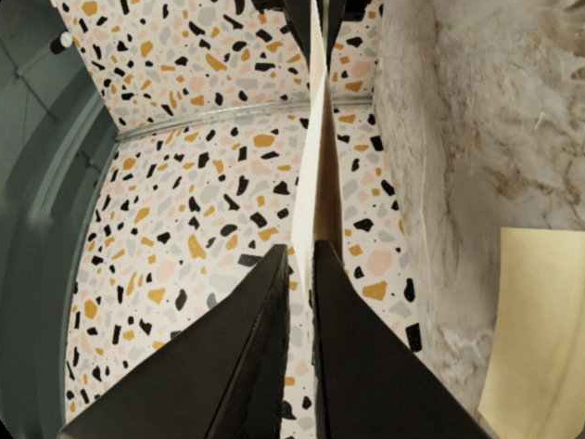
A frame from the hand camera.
[INFO] camera depth of the letter at (x=316, y=220): 14.7 cm.
[INFO] the point at (x=431, y=30) depth estimate: 25.4 cm.
[INFO] the yellow envelope at (x=557, y=331) observed depth: 10.5 cm.
[INFO] straight-line distance the letter at (x=316, y=220) to the yellow envelope at (x=557, y=331): 20.1 cm.
[INFO] deeper object, the point at (x=476, y=382) vs the point at (x=274, y=55): The point at (x=274, y=55).
[INFO] farther object (the point at (x=206, y=143) | the point at (x=547, y=260)): The point at (x=206, y=143).
[INFO] the point at (x=547, y=260) to the point at (x=476, y=382) dist: 18.6 cm.
